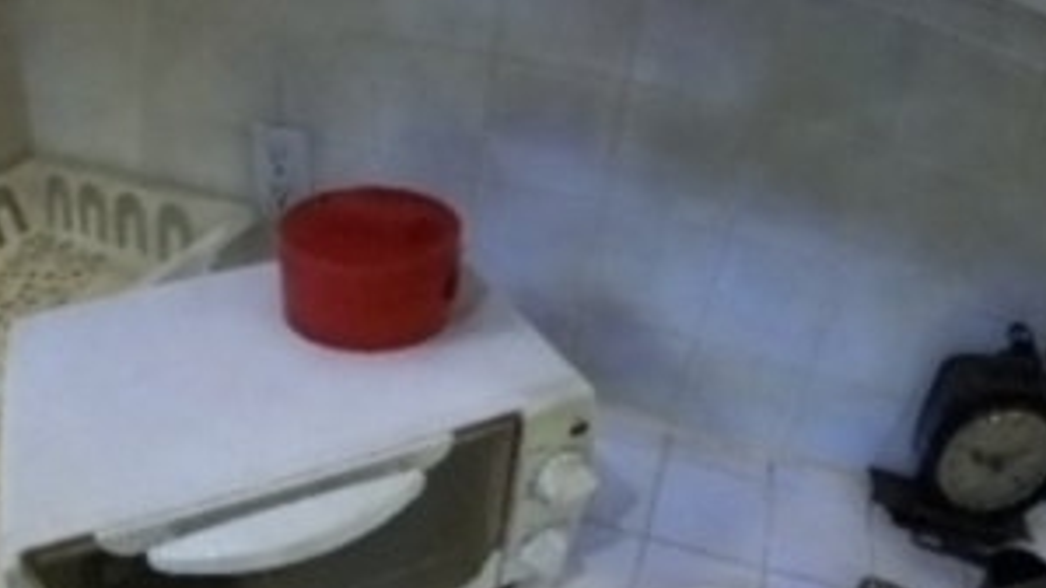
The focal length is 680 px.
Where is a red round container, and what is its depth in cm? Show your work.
Position in the image: (351, 288)
Edge pixels: (279, 269), (458, 269)
Size in the image = 458 - 279 = 179 px
Physical size ≈ 10.8 cm
Distance from the camera = focal length * physical size / size in the image = 680 * 10.8 / 179 = 41.0 cm
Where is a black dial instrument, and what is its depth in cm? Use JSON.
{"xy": [977, 470], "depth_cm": 52.1}
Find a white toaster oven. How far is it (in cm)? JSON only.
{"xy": [204, 547], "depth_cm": 28.5}
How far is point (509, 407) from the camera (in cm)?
38.6
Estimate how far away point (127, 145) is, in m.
0.73
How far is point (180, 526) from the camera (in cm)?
29.6
